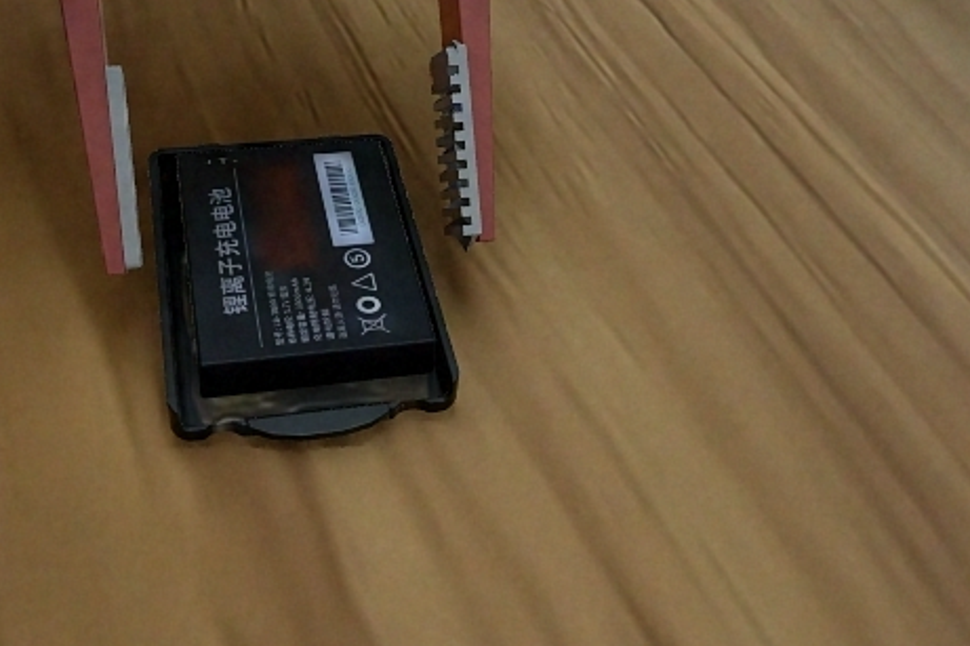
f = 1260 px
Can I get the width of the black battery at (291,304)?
The breadth of the black battery at (291,304) is about 4.9 centimetres.
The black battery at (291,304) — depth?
The black battery at (291,304) has a depth from the camera of 26.5 centimetres.
